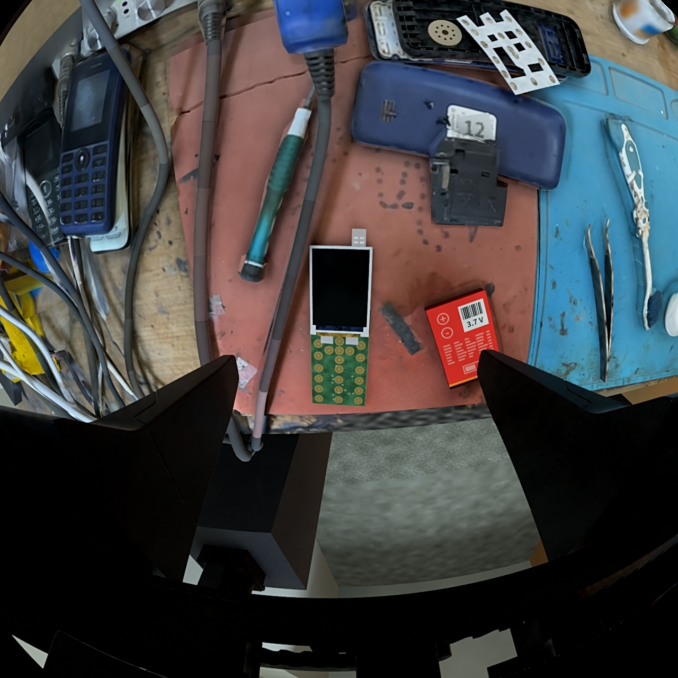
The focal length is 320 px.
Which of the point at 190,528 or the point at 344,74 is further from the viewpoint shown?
the point at 344,74

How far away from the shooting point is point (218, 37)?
10.4 centimetres

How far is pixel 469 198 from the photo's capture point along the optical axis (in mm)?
141

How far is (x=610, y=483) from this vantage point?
0.152 feet

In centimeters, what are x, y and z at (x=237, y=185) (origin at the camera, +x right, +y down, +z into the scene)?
(-5.4, -8.2, 15.3)

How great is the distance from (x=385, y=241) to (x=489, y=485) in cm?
147.5

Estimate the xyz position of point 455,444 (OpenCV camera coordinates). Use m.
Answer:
(0.462, 0.418, 1.178)

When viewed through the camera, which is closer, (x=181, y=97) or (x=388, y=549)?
(x=181, y=97)

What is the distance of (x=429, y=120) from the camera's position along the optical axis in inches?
4.99

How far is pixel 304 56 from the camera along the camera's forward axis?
0.306ft

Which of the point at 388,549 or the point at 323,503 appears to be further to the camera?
the point at 388,549

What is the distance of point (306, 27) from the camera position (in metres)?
0.077

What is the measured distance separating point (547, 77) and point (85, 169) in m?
0.256

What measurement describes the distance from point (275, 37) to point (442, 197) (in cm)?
13.0

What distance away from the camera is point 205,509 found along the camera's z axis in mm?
306

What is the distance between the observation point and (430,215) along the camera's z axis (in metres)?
0.152

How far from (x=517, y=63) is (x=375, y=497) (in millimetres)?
1489
